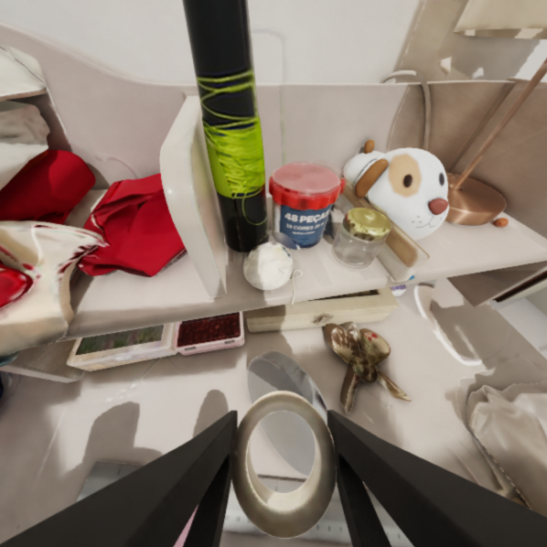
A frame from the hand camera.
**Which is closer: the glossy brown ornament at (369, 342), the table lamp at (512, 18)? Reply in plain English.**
Of the glossy brown ornament at (369, 342) and the table lamp at (512, 18), the one in front from the camera's view is the table lamp.

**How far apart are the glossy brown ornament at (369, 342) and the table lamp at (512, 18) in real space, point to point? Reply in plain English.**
distance from the glossy brown ornament at (369, 342) to the table lamp at (512, 18) is roughly 12.2 in

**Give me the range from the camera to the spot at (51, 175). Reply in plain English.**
Measured from the camera, the spot at (51, 175) is 6.3 in away.

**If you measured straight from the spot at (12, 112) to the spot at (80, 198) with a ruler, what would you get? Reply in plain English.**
The distance from the spot at (12, 112) to the spot at (80, 198) is 2.7 in.

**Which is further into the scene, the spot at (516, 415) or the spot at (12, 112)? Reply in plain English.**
Of the spot at (516, 415) and the spot at (12, 112), the one farther from the camera is the spot at (516, 415).

